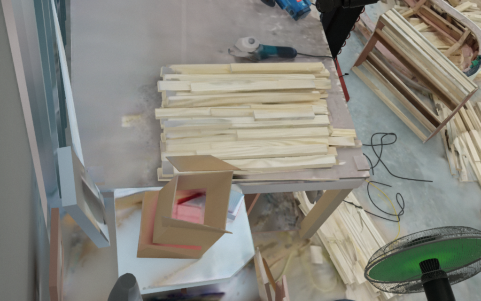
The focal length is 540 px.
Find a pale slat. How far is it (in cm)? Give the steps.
Pixel: (219, 89)
Edge pixels: (190, 88), (315, 85)
Span in the image = sqrt((315 - 190)^2 + (88 - 85)^2) = 125 px
Actual span ≈ 56.4 cm
Depth = focal length * actual span / span in the image = 540 * 56.4 / 125 = 243.6 cm
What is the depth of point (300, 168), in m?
2.27
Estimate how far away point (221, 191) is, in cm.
198.8
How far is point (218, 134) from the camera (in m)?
2.23
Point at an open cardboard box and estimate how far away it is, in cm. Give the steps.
Pixel: (197, 215)
Edge pixels: (141, 213), (227, 215)
Span in the image = sqrt((227 - 141)^2 + (215 - 213)^2) = 86 px
Actual span ≈ 30.3 cm
Depth = focal length * actual span / span in the image = 540 * 30.3 / 86 = 190.3 cm
